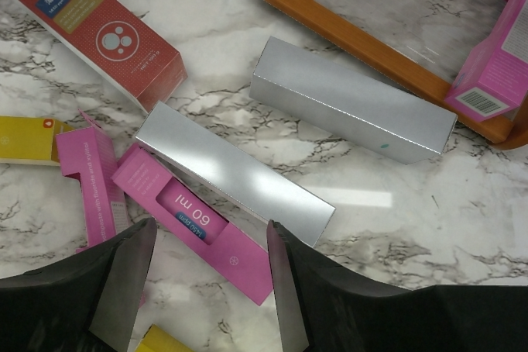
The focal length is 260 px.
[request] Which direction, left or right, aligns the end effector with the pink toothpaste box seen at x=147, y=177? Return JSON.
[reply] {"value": "left"}
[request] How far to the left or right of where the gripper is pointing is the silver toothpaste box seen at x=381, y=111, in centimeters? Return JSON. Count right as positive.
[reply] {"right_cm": 13.3}
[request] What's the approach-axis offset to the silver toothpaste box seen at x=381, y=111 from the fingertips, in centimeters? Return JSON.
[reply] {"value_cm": 10.8}
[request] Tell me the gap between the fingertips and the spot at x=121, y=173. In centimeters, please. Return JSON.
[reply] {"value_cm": 11.5}
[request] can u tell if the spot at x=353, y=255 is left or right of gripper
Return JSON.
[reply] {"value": "right"}
